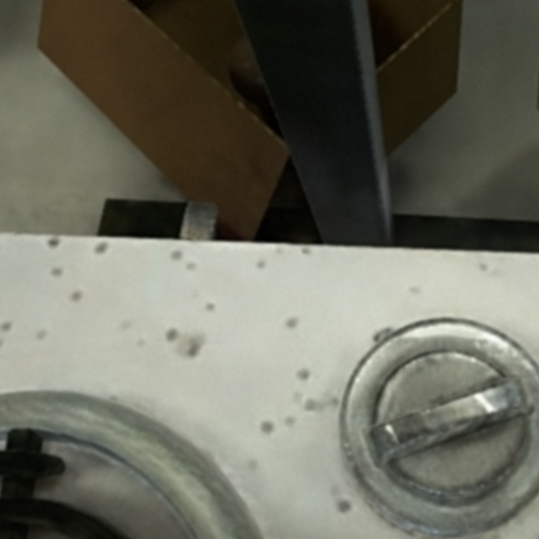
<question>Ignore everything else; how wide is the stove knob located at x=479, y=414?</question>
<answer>1.4 in</answer>
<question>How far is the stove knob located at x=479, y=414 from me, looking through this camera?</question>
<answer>6.2 in</answer>
